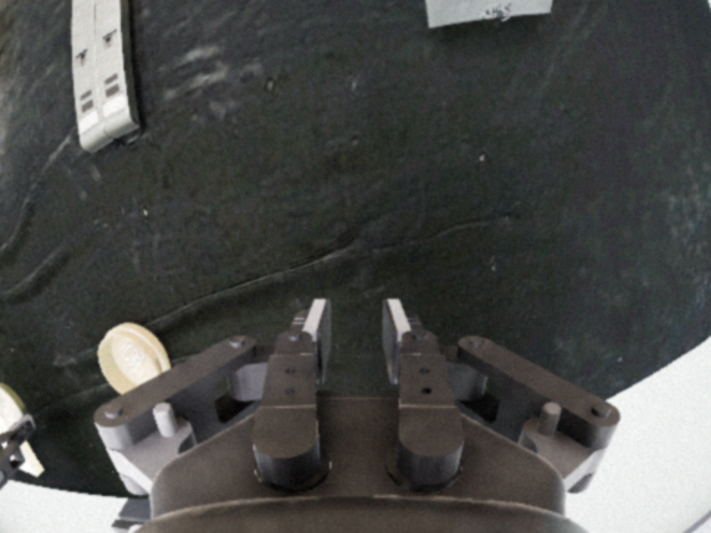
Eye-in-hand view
The surface at (348, 315) is how far from the camera? 28.1 cm.
The surface at (621, 174) is how far from the camera? 25.0 cm.
The round container located at (122, 382) is how far from the camera? 28.9 cm.
The surface at (62, 474) is how far from the camera? 35.5 cm.
The surface at (99, 9) is how far from the camera? 19.4 cm.
